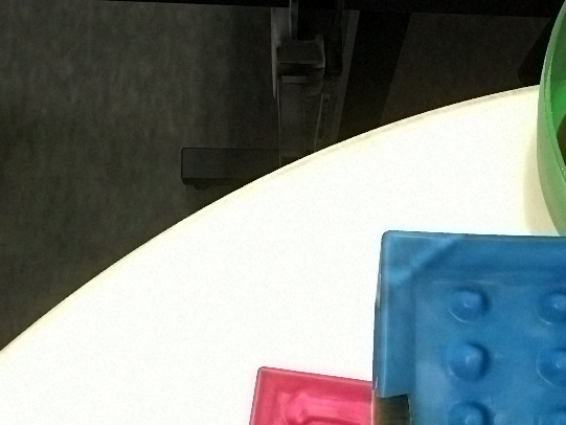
Query: Based on this photo, what's the distance between the blue cube at pixel (494,406) and the spot at (358,208)?
Result: 177 mm
Query: camera to the blue cube at pixel (494,406) distance pls
Result: 151 mm
Query: Tell me how far into the scene the spot at (162,246) sits, measured from the camera.
Result: 318 mm
Query: Need the closer of the spot at (358,208) and the spot at (151,227) to the camera.
Result: the spot at (358,208)
